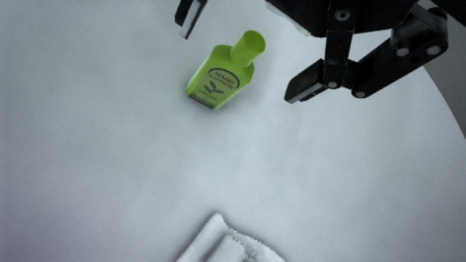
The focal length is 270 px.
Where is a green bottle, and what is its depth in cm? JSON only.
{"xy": [225, 78], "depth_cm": 23.7}
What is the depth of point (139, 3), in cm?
29.8
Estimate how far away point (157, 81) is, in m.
0.284
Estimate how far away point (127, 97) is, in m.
0.266
